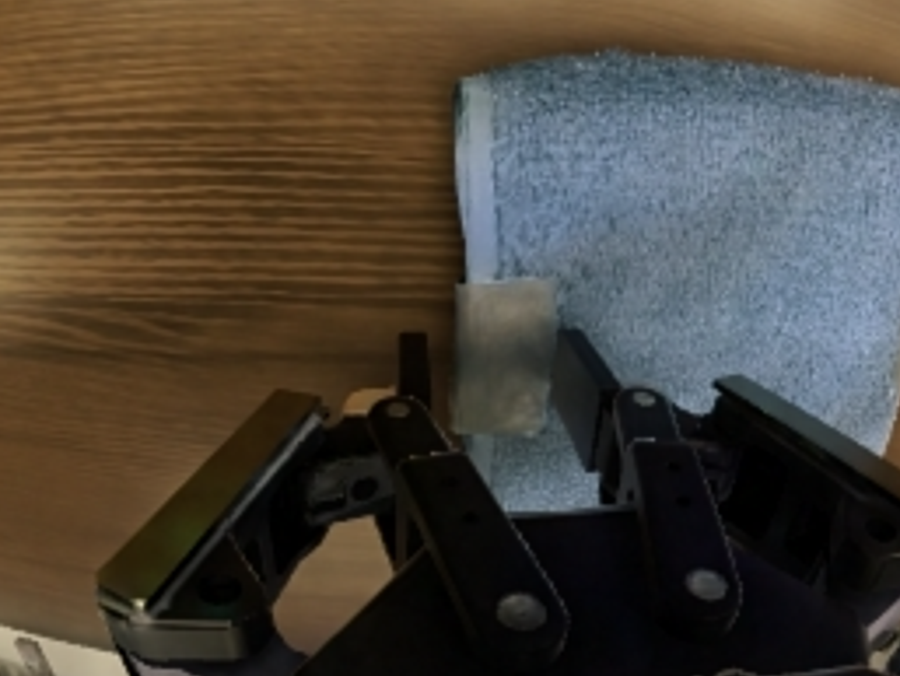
Do I correct left or right to get aligned with the point at column 194, row 152?
left
Using the camera on my hand, how far up or down is the point at column 148, row 103 from where I point in cm?
up: 6.7
how far ahead along the gripper direction is the point at column 194, row 152
(Unit: cm)
1.1
